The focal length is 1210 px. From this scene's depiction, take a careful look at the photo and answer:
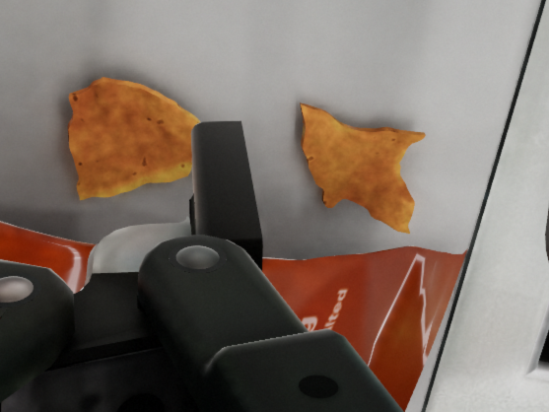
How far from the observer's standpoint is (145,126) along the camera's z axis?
20.0 cm

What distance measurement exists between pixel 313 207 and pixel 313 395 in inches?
4.68

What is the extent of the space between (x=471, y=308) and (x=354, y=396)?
0.430 feet

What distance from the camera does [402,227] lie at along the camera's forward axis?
0.214 metres

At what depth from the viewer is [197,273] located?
0.119 m

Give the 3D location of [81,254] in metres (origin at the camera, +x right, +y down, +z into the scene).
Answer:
(-0.027, 0.007, 0.170)

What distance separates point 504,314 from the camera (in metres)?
0.222

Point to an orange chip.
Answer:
(359, 178)

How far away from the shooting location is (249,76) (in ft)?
0.655

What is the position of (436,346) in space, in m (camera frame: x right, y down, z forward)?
(0.029, 0.025, 0.226)

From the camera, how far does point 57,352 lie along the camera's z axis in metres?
0.113

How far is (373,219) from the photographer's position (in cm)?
21.3

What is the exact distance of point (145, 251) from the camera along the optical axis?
0.437 feet

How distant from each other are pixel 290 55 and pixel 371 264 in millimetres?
36
